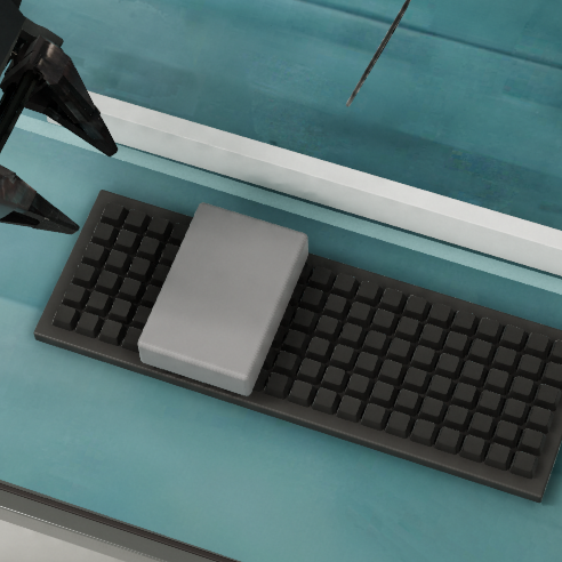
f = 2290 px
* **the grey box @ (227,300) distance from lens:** 169 cm
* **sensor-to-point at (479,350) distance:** 170 cm
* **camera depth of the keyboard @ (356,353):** 171 cm
